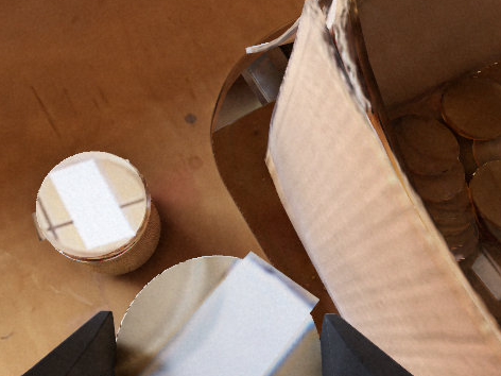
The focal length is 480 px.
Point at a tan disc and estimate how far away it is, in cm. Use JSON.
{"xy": [185, 358], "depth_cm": 11.5}
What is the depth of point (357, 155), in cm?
15.0
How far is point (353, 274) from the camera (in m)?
0.200
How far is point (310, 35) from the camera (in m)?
0.156
